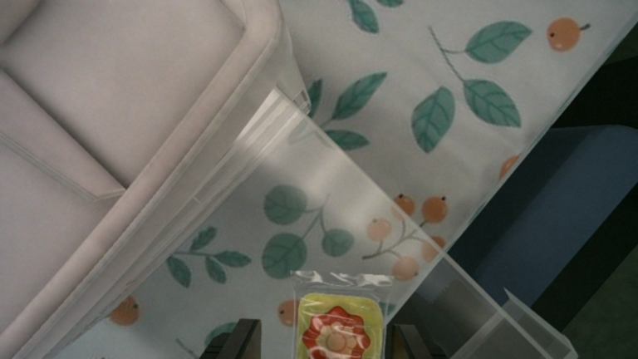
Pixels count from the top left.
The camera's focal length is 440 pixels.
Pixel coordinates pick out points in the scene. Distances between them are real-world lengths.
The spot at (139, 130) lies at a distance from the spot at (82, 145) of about 0.6 inches.
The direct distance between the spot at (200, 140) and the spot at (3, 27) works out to 2.5 inches.
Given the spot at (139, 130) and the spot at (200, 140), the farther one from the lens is the spot at (139, 130).
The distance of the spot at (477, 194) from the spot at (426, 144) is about 2.0 inches.
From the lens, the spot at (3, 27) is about 4.3 inches away.
